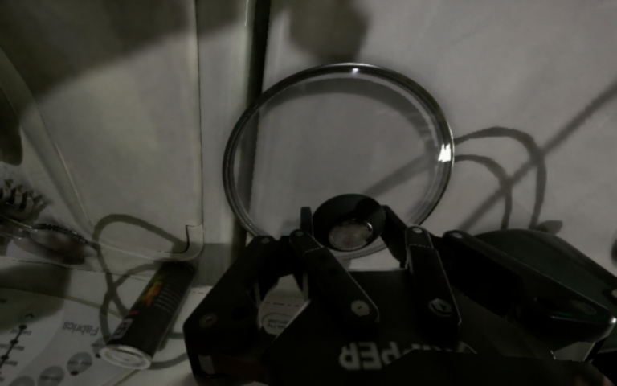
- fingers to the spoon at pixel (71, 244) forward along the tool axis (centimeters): 4.9
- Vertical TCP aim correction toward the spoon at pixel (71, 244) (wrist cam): down
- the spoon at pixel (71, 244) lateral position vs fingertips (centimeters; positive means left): 27.8
